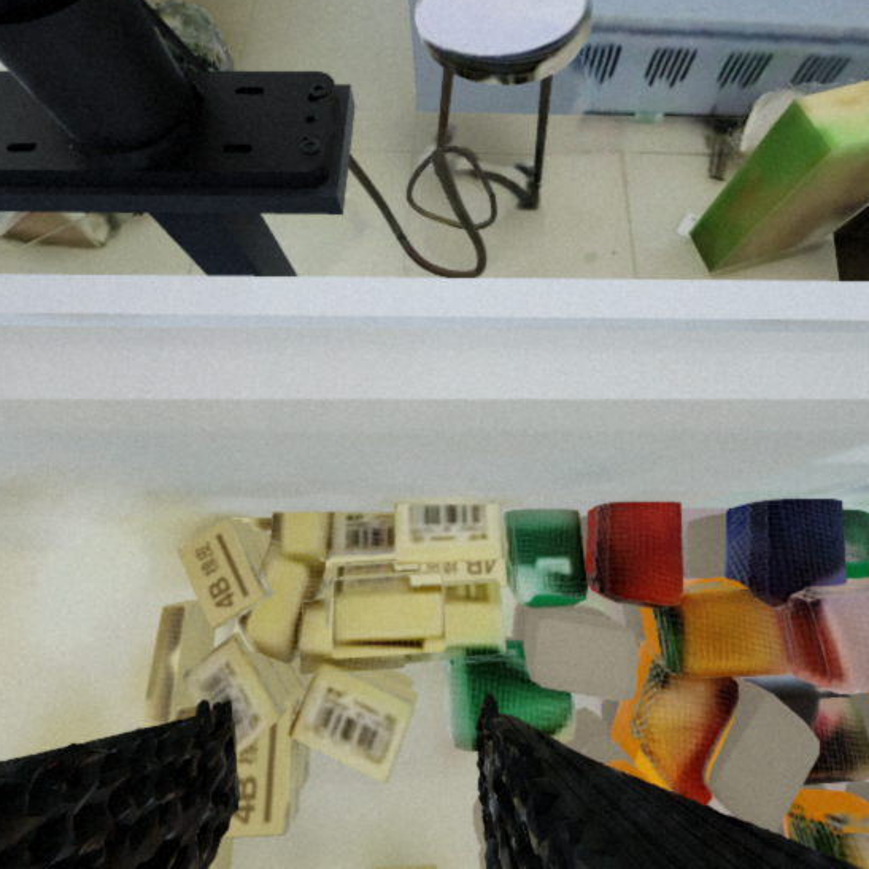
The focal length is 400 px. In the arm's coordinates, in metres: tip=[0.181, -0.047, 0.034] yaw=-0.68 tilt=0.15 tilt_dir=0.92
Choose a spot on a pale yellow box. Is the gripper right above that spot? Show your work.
Pale yellow box: pixel (383, 618)
Where the gripper would land: (399, 661)
Error right in the picture ≈ -0.004 m
Error up in the picture ≈ 0.014 m
Picture right, in the arm's axes = (cos(yaw), sin(yaw)) = (cos(-0.68), sin(-0.68)) = (0.778, -0.629)
Picture up, in the arm's axes = (-sin(yaw), cos(yaw)) = (0.629, 0.778)
Move = error right * picture right + error up * picture up = -0.004 * (0.778, -0.629) + 0.014 * (0.629, 0.778) = (0.006, 0.013) m
Target = tip + move = (0.181, -0.047) + (0.006, 0.013) = (0.187, -0.034) m
Distance to move = sqrt(0.006^2 + 0.013^2) = 0.014 m
Lined up (within 0.02 m)? 0.014 < 0.02, so yes
